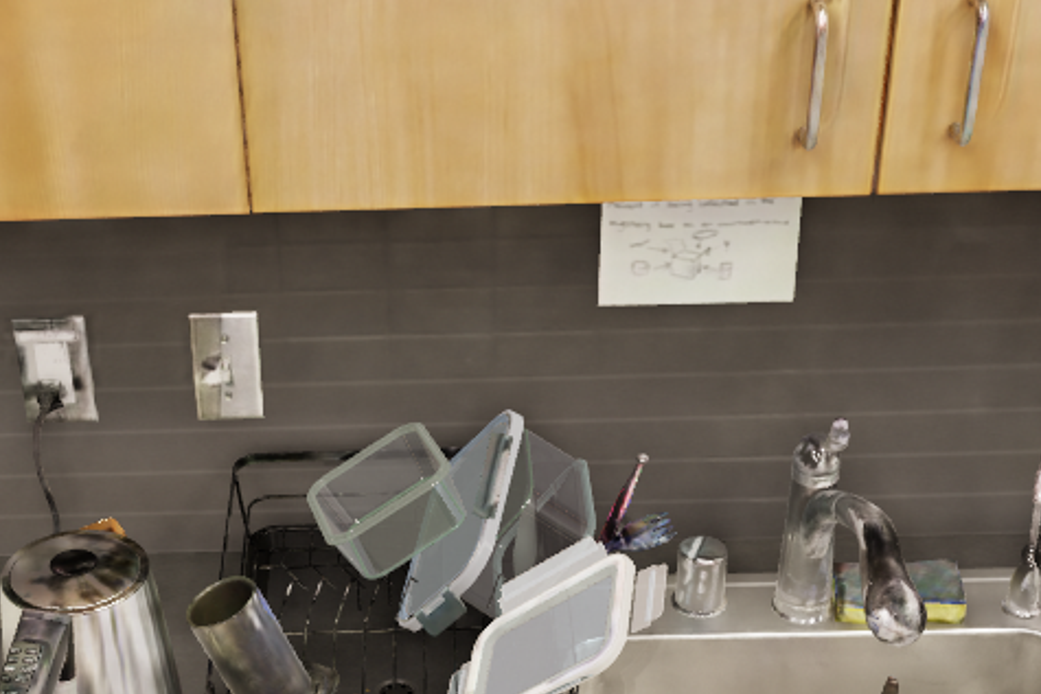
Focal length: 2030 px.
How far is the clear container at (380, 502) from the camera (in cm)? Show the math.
Real span: about 12.9 cm
Edges: (326, 542), (450, 464)
Span in the image = sqrt((450 - 326)^2 + (542 - 464)^2) = 146 px
Distance = focal length * real span / span in the image = 2030 * 12.9 / 146 = 179.4 cm
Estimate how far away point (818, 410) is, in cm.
192.7
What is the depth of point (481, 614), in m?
1.884
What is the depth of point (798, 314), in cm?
186.7
